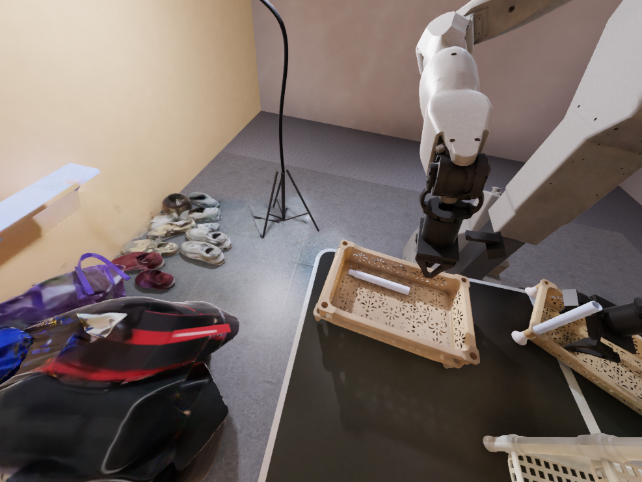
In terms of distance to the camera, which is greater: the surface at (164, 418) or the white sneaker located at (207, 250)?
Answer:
the white sneaker located at (207, 250)
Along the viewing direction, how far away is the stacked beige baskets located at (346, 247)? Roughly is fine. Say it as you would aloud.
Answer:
fifty-seven centimetres
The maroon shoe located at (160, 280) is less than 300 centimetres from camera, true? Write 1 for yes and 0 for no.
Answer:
1
